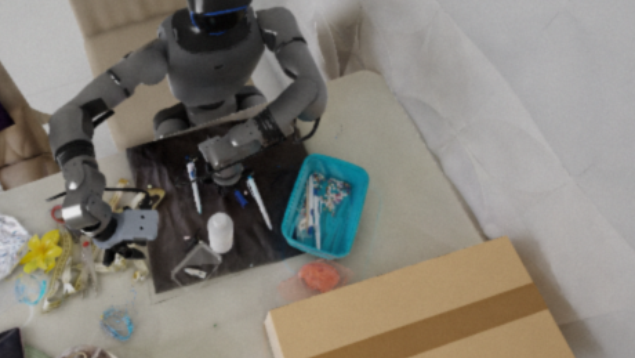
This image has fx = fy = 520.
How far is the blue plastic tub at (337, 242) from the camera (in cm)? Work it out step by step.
Actual span ≈ 14.9 cm
Edges: (291, 195), (360, 218)
Span in the image = √((360 − 291)² + (218 − 195)²) = 73 px
Depth = focal length × actual span ÷ span in the image = 520 × 14.9 ÷ 73 = 106.1 cm
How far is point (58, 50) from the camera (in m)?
2.312
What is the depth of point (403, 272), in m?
0.947
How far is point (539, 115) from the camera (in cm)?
87.0
